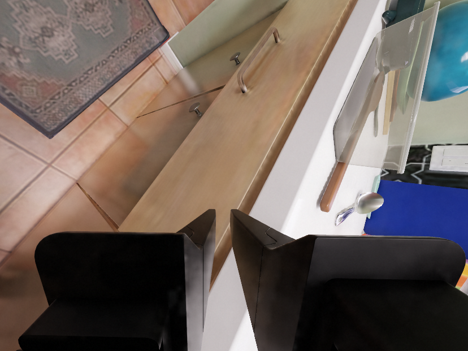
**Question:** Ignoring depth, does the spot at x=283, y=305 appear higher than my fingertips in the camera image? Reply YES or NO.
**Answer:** NO

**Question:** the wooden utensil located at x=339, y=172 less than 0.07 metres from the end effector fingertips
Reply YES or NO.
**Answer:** NO

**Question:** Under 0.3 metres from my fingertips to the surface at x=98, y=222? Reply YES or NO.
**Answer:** NO

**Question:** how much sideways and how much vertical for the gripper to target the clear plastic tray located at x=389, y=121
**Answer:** 0.146 metres to the right, 0.060 metres up

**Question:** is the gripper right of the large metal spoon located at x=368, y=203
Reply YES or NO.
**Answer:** NO

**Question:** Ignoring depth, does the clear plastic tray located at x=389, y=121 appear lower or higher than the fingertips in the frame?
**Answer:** higher

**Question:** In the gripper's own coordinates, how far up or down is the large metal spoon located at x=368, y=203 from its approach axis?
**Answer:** 0.098 metres down

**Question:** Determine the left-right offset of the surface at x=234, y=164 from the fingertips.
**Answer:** 0.022 metres to the right

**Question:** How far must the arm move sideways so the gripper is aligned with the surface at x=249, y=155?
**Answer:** 0.040 metres to the right

